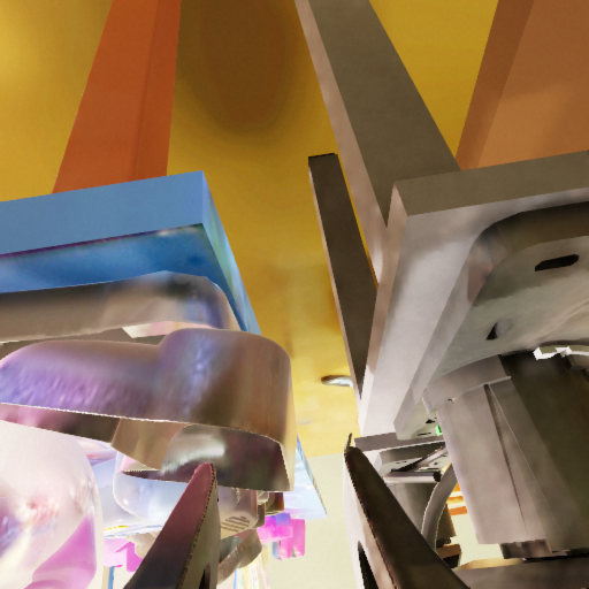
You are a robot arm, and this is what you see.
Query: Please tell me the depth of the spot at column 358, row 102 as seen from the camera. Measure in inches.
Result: The estimated depth of the spot at column 358, row 102 from the camera is 10.3 inches.
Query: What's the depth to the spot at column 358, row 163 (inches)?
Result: The spot at column 358, row 163 sits 9.7 inches from the camera.
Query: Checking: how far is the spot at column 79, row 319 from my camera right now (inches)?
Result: Relative to the camera, the spot at column 79, row 319 sits at a depth of 4.0 inches.
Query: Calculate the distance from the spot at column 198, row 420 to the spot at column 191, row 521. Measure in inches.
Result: As the crow flies, the spot at column 198, row 420 to the spot at column 191, row 521 is 0.8 inches.
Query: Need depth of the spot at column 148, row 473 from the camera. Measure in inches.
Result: In this image, the depth of the spot at column 148, row 473 is roughly 7.2 inches.
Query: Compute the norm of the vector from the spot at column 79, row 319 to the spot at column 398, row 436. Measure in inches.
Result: The actual distance between the spot at column 79, row 319 and the spot at column 398, row 436 is close to 8.1 inches.
